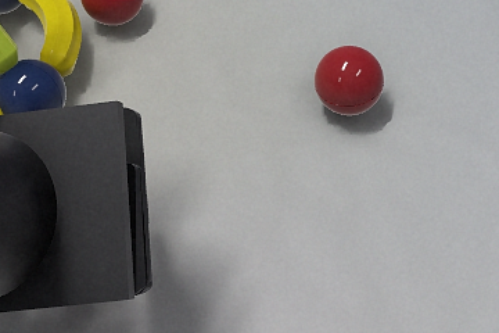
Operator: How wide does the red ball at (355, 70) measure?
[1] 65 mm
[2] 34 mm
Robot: 2
